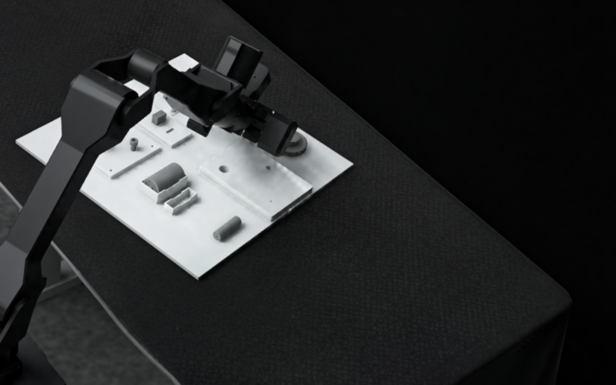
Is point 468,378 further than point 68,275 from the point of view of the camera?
No

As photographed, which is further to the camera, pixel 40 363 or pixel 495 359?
pixel 495 359

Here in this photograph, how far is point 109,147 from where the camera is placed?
4.127ft

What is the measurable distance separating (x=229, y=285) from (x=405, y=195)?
1.225 feet

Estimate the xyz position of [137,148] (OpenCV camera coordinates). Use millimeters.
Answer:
(-268, -70, 1659)

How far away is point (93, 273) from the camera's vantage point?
1.470 m

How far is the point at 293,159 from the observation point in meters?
1.727

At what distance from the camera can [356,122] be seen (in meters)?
1.843

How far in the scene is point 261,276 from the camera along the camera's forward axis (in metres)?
1.529

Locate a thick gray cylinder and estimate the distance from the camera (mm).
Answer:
[157, 183], 1574 mm

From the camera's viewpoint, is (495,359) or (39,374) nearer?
(39,374)

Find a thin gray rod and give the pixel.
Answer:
(231, 222)

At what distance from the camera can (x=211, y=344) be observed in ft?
4.648

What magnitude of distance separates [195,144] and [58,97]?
0.802ft

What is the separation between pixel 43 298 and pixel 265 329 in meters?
1.117

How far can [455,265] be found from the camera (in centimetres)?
162.5

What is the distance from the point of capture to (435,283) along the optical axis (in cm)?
158.7

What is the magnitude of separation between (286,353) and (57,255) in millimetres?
1085

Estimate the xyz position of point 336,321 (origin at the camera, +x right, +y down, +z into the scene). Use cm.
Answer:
(4.0, 18.3, 149.1)
